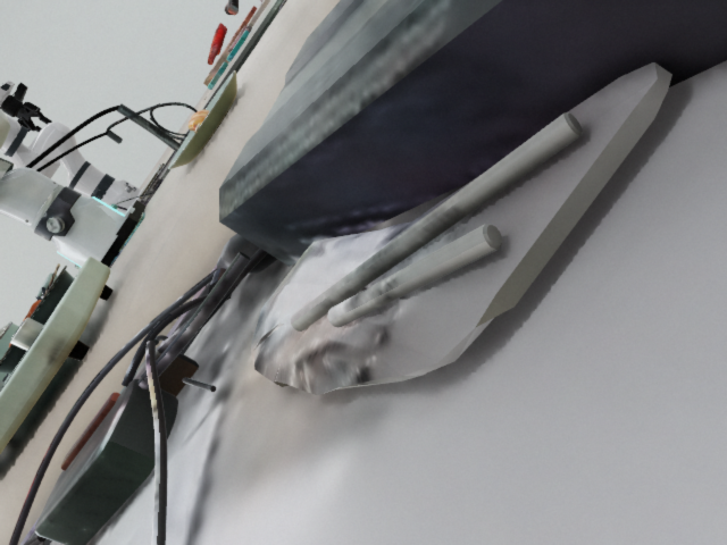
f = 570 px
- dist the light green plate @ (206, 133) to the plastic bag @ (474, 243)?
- 84 cm
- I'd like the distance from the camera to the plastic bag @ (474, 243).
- 12 cm
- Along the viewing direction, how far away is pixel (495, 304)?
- 12 cm
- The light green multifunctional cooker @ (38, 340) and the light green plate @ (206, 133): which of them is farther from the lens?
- the light green plate
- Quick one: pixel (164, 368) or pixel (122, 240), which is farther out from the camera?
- pixel (122, 240)
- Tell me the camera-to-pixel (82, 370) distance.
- 60 cm
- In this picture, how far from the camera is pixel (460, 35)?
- 13 cm
